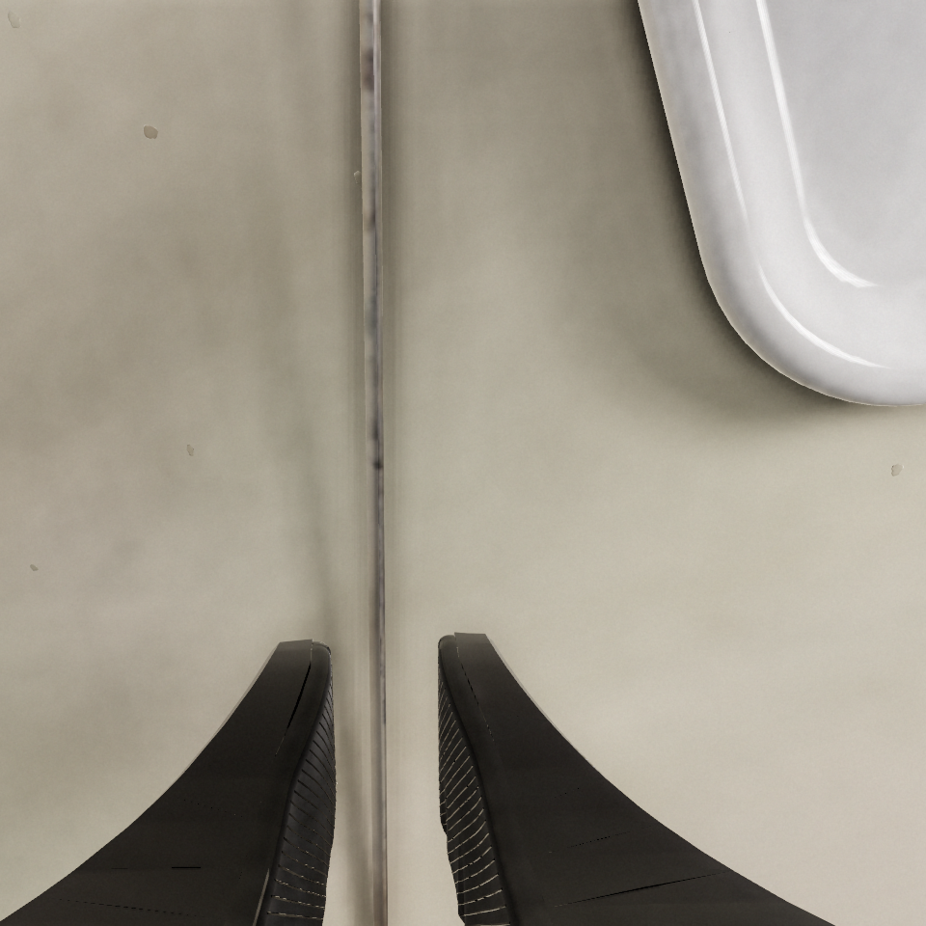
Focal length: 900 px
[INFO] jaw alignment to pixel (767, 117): 53 mm to the right and 73 mm up
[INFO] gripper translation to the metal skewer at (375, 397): 1 mm to the left, 34 mm up and 26 mm forward
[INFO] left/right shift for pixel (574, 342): 30 mm to the right
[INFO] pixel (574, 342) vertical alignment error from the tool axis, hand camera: 40 mm up
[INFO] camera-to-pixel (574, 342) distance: 140 mm
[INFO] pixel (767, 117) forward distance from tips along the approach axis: 31 mm
